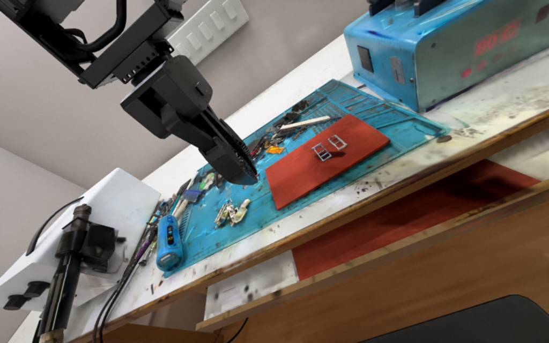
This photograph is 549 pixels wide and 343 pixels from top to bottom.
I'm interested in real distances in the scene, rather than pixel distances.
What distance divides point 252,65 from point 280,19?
159 mm

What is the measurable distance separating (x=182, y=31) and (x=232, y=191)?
0.517 m

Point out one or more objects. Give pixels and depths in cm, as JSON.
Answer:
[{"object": "red mat", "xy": [305, 165], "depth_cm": 27.9}, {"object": "black heat gun", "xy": [62, 309], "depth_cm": 24.9}]

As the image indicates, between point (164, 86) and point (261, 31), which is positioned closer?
point (164, 86)

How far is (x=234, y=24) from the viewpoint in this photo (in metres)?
0.533

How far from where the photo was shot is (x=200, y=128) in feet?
0.643

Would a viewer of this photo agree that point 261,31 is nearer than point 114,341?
Yes

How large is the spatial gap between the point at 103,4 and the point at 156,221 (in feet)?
2.012

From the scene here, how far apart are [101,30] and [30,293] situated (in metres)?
0.661

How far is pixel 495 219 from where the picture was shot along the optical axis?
17.4 centimetres

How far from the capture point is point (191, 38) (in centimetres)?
53.2

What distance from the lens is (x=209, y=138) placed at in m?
0.193

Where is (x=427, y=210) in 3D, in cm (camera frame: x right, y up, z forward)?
(17.0, -4.4, 19.8)

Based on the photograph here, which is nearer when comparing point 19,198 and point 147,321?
point 19,198

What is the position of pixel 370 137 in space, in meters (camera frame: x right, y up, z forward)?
(0.130, 0.046, 0.243)

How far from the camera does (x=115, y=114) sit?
2.168 feet

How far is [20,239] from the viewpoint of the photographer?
597mm

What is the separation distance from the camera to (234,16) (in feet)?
1.699
